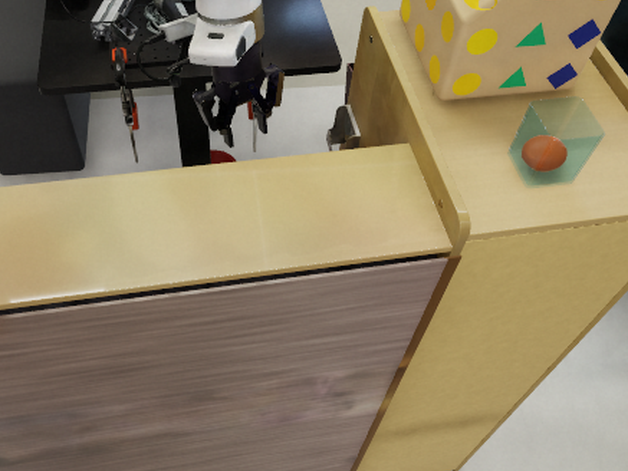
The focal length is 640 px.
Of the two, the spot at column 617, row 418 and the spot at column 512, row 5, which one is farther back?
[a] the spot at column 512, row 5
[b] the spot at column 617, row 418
[b]
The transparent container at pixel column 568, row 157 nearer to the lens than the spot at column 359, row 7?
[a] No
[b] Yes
[b]
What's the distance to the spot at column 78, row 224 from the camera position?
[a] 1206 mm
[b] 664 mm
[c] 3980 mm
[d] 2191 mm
[b]
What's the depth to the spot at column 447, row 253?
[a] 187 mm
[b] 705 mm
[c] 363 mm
[b]
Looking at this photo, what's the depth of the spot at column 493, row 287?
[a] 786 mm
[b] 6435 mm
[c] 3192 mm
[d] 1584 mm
[a]
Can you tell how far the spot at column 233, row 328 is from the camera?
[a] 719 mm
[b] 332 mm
[a]
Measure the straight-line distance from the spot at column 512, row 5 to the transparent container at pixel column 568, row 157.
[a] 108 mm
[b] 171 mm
[b]
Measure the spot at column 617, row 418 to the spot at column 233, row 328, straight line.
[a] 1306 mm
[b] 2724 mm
[a]
